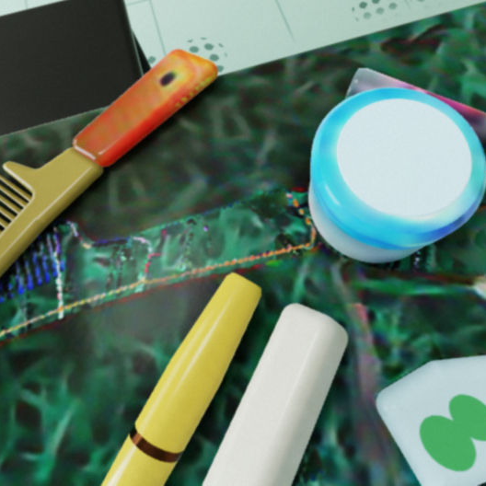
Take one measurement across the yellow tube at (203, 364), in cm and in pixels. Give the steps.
Real size ~ 1.7 cm
Opposite edges: (177, 349), (223, 375)
Apparent size = sqrt((223 - 177)**2 + (375 - 349)**2) = 53 px
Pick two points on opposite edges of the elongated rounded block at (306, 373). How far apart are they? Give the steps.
Real size ~ 2.4 cm
Opposite edges: (263, 354), (330, 385)
Apparent size = sqrt((330 - 263)**2 + (385 - 354)**2) = 74 px
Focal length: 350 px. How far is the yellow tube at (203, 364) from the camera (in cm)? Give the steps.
Depth = focal length * real size / apparent size = 350 * 1.7 / 53 = 11.2 cm
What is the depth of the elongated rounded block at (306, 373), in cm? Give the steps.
Depth = focal length * real size / apparent size = 350 * 2.4 / 74 = 11.4 cm
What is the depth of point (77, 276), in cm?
14.0
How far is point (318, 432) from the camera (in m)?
0.121
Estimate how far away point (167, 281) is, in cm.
13.9
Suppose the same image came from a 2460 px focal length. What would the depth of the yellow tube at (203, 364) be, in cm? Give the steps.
Depth = focal length * real size / apparent size = 2460 * 1.7 / 53 = 78.9 cm
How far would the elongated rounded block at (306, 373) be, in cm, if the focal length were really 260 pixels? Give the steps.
Depth = focal length * real size / apparent size = 260 * 2.4 / 74 = 8.4 cm
